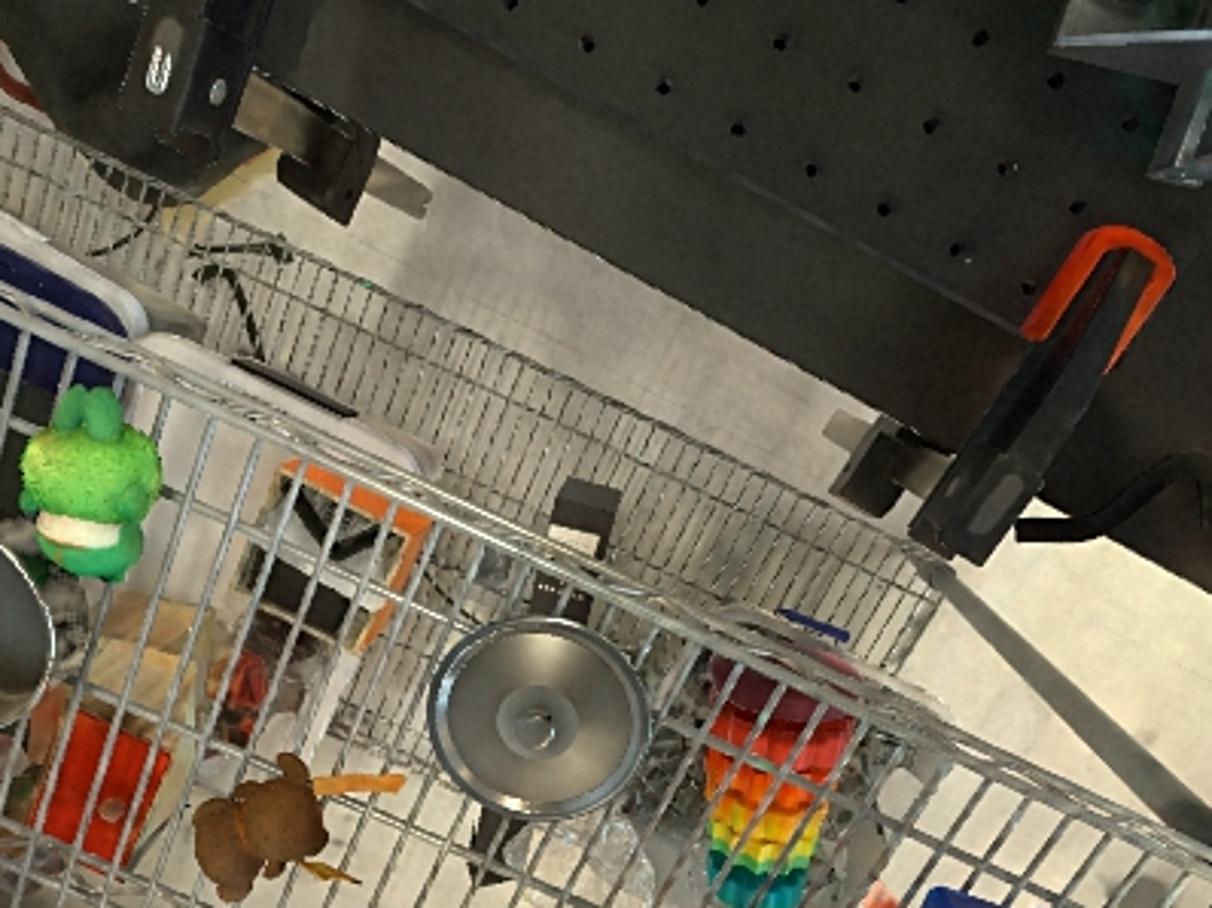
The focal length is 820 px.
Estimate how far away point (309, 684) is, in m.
0.841
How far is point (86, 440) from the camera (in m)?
0.310
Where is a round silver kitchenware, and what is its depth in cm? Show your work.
Location: (552, 681)
Edge pixels: (427, 719), (651, 719)
Apparent size = 651 - 427 = 224 px
Real size ≈ 9.7 cm
Distance = focal length · real size / apparent size = 820 · 9.7 / 224 = 35.5 cm
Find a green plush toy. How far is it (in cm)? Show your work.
Location: (92, 495)
Edge pixels: (61, 566), (117, 399)
Apparent size = √((117 - 61)² + (566 - 399)²) = 176 px
Real size ≈ 7.0 cm
Distance = focal length · real size / apparent size = 820 · 7.0 / 176 = 32.6 cm
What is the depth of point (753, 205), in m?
0.262
